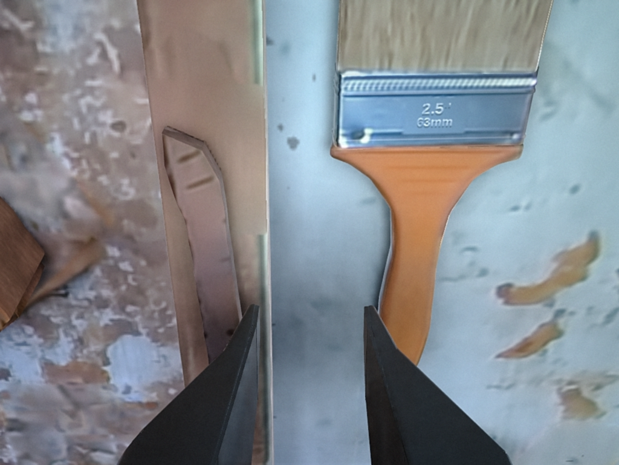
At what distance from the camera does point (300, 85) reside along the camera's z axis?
22.0cm

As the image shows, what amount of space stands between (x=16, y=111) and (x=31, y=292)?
6.9cm

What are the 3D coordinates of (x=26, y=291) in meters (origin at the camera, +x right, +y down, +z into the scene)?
(-0.108, 0.022, 0.238)

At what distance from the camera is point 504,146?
222mm

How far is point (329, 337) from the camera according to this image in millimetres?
285

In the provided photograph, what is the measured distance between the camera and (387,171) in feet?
0.74

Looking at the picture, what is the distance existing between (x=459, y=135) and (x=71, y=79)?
5.36 inches

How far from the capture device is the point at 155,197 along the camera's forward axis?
0.793 feet

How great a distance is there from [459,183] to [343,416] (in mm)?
144

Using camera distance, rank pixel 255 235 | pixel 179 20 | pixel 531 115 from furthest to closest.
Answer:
pixel 531 115
pixel 255 235
pixel 179 20

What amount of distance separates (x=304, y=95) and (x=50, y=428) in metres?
0.21

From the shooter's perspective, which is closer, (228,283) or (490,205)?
(228,283)

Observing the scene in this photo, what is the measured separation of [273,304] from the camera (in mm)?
273

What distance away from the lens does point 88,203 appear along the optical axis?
24.2 centimetres

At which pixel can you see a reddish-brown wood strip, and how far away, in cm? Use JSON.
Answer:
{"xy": [208, 229], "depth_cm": 18.8}

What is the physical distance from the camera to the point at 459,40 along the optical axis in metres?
0.20

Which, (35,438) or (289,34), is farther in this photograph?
(35,438)

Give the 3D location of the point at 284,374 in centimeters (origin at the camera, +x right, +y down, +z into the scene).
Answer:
(-1.2, 6.7, 29.6)
